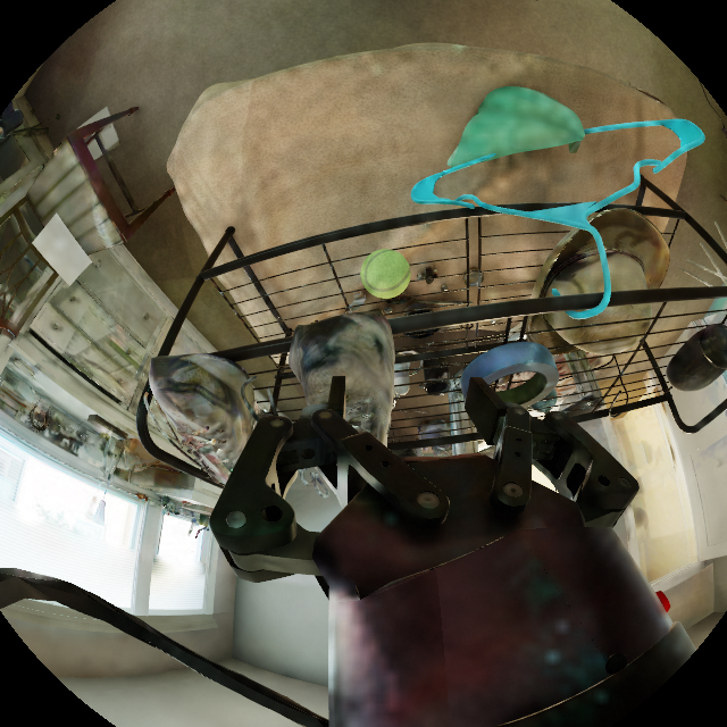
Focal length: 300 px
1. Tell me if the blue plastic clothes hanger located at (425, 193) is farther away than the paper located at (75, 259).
No.
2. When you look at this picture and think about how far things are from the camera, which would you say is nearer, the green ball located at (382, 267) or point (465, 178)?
From the camera's viewpoint, the closer of the green ball located at (382, 267) and point (465, 178) is the green ball located at (382, 267).
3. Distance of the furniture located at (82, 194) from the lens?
The distance between the lens and the furniture located at (82, 194) is 23.6 inches.
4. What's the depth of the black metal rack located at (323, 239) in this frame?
The distance between the lens and the black metal rack located at (323, 239) is 14.2 inches.
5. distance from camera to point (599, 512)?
The distance from the camera to point (599, 512) comes out to 2.9 inches.
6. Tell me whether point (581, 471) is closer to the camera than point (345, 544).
No.
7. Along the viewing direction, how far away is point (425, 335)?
In camera coordinates, point (425, 335) has a depth of 27.0 inches.
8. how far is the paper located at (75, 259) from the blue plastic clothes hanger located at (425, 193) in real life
The estimated distance from the paper located at (75, 259) to the blue plastic clothes hanger located at (425, 193) is 54.5 inches.
